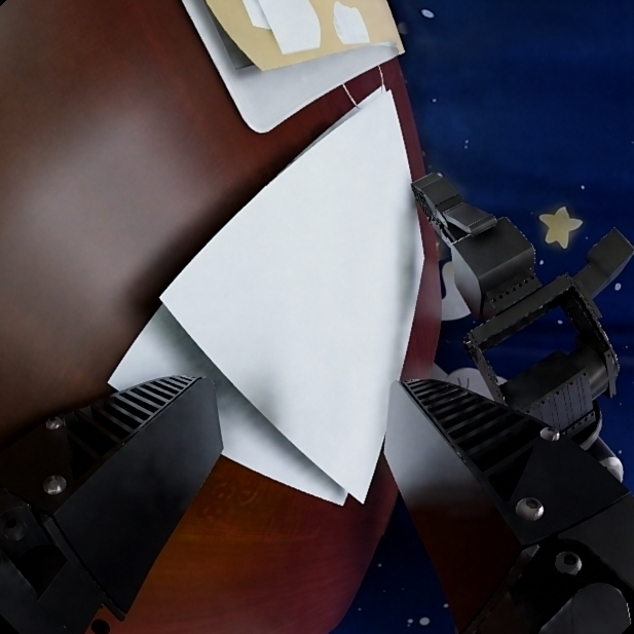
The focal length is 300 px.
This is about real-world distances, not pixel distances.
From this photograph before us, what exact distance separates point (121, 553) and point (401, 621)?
0.512 meters

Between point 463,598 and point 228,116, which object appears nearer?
point 463,598

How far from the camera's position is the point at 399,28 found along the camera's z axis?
0.227 m

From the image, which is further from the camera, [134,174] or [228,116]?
[228,116]

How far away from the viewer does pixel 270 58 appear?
0.272ft

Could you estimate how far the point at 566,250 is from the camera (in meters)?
0.353

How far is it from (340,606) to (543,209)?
0.601 m

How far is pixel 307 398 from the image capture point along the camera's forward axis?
0.113m

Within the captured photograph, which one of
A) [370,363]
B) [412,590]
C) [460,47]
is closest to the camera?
[370,363]

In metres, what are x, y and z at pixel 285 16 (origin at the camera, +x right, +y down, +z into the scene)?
(-0.014, -0.130, 0.086)

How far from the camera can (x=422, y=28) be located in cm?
21.6

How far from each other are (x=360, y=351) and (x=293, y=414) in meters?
0.068

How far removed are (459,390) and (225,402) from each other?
73 mm

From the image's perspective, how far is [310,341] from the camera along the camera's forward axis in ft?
0.373

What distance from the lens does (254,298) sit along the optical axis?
0.275 feet

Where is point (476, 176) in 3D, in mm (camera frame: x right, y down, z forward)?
(213, -187, 338)

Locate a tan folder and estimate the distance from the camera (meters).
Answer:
(273, 95), 0.100 meters

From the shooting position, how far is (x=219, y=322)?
0.072 meters
